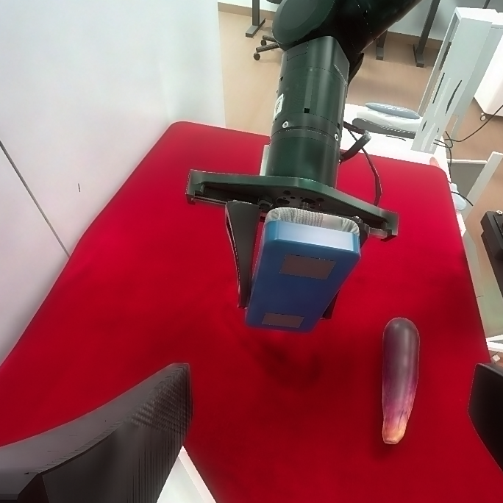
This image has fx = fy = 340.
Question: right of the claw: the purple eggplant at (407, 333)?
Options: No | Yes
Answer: Yes

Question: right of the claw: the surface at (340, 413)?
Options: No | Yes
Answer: Yes

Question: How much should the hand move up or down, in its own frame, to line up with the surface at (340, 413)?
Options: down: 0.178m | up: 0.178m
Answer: down: 0.178m

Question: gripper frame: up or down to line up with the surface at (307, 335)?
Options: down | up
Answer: down

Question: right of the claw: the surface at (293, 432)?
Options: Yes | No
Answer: No

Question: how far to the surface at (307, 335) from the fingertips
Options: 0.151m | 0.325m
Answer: 0.325m

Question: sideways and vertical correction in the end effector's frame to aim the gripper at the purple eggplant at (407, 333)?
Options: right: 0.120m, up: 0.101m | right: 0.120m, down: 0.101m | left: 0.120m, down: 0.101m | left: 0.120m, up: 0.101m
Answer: right: 0.120m, down: 0.101m

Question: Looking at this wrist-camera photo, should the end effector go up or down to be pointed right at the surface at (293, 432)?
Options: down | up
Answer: down

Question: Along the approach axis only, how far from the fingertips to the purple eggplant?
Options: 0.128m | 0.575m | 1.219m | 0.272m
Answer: 0.272m

